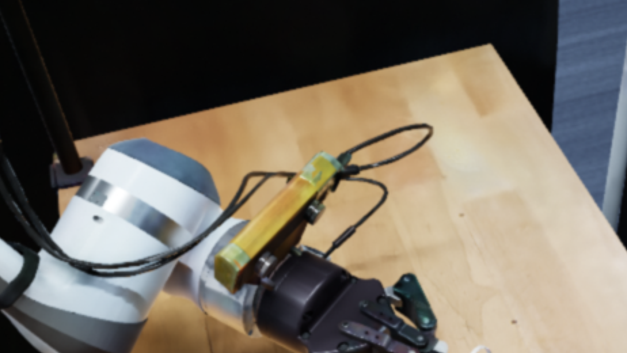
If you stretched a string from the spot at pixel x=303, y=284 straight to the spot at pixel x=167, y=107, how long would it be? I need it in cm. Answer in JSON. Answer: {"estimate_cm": 61.8}
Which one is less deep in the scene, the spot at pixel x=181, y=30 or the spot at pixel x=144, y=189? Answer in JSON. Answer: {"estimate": "spot at pixel x=144, y=189"}
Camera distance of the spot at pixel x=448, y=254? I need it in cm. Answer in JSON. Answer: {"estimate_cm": 105.3}
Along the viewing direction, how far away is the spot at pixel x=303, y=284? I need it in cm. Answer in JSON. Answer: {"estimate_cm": 76.7}
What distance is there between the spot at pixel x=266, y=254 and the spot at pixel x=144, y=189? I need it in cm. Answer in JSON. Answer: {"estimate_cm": 10.6}
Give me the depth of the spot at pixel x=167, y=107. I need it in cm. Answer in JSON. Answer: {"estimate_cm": 132.9}
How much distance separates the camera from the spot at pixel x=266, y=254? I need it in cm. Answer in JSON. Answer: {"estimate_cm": 73.0}
